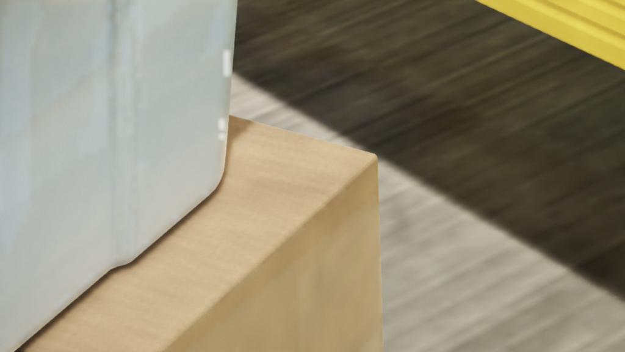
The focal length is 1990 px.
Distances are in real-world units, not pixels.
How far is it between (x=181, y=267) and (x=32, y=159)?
11.3 centimetres

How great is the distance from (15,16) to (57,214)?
10.0cm

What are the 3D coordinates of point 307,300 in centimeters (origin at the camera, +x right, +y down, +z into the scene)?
(-0.2, 5.6, 90.2)

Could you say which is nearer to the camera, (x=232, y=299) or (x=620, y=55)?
(x=232, y=299)

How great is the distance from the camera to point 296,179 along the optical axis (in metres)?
0.913

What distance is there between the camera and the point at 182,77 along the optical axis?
83.8cm

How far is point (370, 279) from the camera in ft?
3.127

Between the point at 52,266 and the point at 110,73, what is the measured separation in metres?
0.081

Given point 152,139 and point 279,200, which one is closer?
point 152,139

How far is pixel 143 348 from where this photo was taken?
0.801 m

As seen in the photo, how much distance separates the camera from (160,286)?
2.754 feet

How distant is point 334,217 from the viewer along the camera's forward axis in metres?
0.906

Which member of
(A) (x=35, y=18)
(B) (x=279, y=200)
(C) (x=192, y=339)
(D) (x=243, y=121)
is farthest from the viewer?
(D) (x=243, y=121)

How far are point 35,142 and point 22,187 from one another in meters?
0.018

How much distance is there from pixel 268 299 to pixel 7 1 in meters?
0.214

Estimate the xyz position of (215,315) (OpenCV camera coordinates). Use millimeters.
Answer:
(-41, 58, 832)

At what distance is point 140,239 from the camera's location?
849 millimetres

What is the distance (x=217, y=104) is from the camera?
2.866ft

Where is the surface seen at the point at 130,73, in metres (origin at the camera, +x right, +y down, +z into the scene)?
(-0.073, -0.041, 0.800)

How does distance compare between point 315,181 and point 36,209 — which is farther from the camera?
point 315,181

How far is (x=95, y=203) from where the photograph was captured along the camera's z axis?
814mm

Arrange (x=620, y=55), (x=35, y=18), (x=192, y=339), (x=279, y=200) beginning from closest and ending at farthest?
(x=35, y=18) → (x=192, y=339) → (x=279, y=200) → (x=620, y=55)

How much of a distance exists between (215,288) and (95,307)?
51 mm
